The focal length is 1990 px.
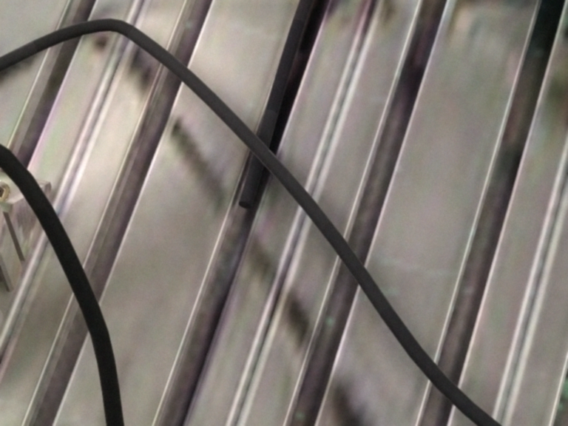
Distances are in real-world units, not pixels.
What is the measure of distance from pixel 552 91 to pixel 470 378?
0.111 metres

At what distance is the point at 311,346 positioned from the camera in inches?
25.05

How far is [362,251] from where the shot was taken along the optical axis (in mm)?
664

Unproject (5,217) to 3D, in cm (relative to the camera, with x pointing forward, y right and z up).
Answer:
(63.0, -8.8, -0.2)

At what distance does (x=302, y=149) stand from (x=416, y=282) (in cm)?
6.4

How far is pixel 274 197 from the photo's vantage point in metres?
0.663

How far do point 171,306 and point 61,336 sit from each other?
0.121 ft

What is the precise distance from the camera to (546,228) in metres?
0.652

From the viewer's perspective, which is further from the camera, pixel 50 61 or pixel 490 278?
pixel 50 61

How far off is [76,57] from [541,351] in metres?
0.193

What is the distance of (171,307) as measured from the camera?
0.645 m

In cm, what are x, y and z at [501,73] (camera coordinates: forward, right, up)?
(68.1, 7.4, 4.8)

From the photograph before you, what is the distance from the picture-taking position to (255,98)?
682mm

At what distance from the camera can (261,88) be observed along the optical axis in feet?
2.242

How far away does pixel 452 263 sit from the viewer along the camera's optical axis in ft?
2.123

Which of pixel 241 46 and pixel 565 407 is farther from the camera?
pixel 241 46

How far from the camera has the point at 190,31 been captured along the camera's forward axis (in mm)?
711

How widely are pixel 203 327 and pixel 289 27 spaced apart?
114 millimetres

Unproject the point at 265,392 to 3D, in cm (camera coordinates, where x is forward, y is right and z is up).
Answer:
(62.8, -0.6, -5.7)

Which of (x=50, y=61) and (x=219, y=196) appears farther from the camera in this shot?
(x=50, y=61)

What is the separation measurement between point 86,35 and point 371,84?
10.3cm
